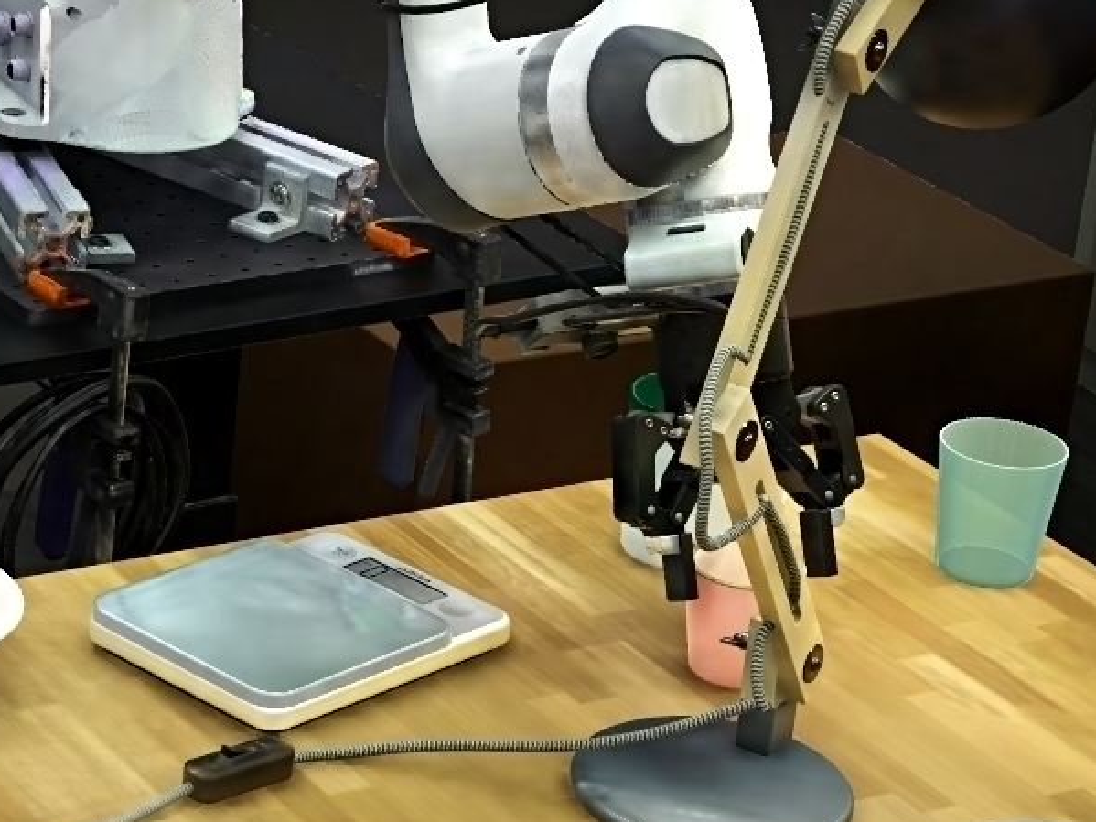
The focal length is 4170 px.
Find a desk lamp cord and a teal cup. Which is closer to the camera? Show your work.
Desk lamp cord: at (736, 533), depth ≈ 207.0 cm
Teal cup: at (992, 478), depth ≈ 243.5 cm
Depths: 207.0 < 243.5
Closer to the camera: desk lamp cord
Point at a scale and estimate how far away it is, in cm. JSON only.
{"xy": [246, 612], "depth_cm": 229.7}
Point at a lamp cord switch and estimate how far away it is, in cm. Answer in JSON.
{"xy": [240, 769], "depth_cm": 214.8}
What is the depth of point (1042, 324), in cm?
413.7
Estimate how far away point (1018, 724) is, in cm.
230.9
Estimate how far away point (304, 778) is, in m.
2.18
